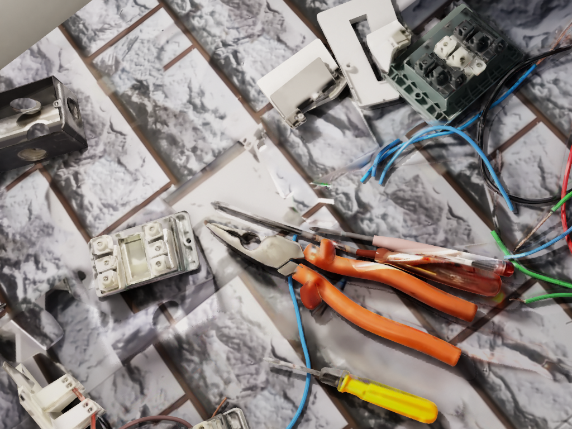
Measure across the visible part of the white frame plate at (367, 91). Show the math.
Actual size: about 6.5 cm
Edges: (339, 65), (409, 32)
Size in the image = sqrt((409 - 339)^2 + (65 - 32)^2) = 77 px
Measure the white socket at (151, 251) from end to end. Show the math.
Actual size: about 9.4 cm
Edges: (92, 269), (194, 238)
Size in the image = sqrt((194 - 92)^2 + (269 - 238)^2) = 107 px
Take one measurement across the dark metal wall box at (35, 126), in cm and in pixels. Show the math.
Actual size: about 6.8 cm
Edges: (24, 84), (45, 159)
Size in the image = sqrt((45 - 24)^2 + (159 - 84)^2) = 78 px
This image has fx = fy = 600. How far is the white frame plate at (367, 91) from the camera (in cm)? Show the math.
Distance = focal length * actual size / size in the image = 600 * 6.5 / 77 = 50.6 cm
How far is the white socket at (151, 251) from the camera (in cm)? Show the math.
Distance = focal length * actual size / size in the image = 600 * 9.4 / 107 = 52.7 cm
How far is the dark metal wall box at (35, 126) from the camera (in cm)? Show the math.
Distance = focal length * actual size / size in the image = 600 * 6.8 / 78 = 52.3 cm
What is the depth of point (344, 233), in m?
0.492
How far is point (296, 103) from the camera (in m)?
0.514
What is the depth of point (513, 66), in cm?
51.0
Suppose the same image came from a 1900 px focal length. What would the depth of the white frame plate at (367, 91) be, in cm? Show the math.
Distance = focal length * actual size / size in the image = 1900 * 6.5 / 77 = 160.4 cm
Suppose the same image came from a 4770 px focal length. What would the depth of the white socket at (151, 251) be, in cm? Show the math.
Distance = focal length * actual size / size in the image = 4770 * 9.4 / 107 = 419.0 cm
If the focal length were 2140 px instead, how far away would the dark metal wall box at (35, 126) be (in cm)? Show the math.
Distance = focal length * actual size / size in the image = 2140 * 6.8 / 78 = 186.6 cm
